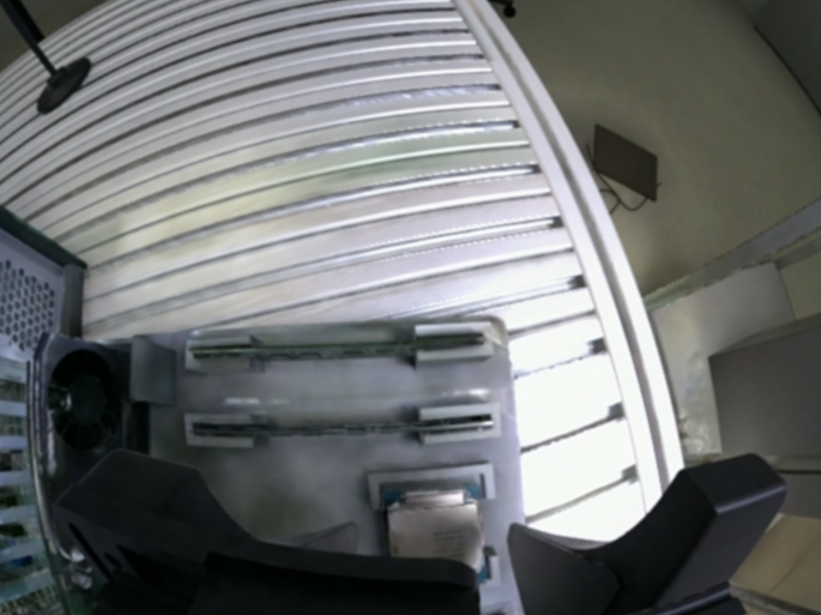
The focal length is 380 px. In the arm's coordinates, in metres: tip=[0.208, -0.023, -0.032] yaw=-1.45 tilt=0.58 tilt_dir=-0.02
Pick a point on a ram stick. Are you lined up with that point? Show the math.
Ram stick: pixel (398, 427)
Where the gripper would land: (430, 523)
Gap right in the image ≈ -0.015 m
Gap up in the image ≈ 0.045 m
Image right, in the arm's axes = (cos(yaw), sin(yaw)) = (cos(-1.45), sin(-1.45)) = (0.121, -0.993)
Image up, in the arm's axes = (-sin(yaw), cos(yaw)) = (0.993, 0.121)
Move = gap right · image right + gap up · image up = -0.015 · (0.121, -0.993) + 0.045 · (0.993, 0.121) = (0.043, 0.020) m
Target = tip + move = (0.208, -0.023) + (0.043, 0.020) = (0.251, -0.003) m
Length of the move = √(0.043² + 0.020²) = 0.047 m
Lined up (within 0.02 m)? 0.047 ≥ 0.02, so no
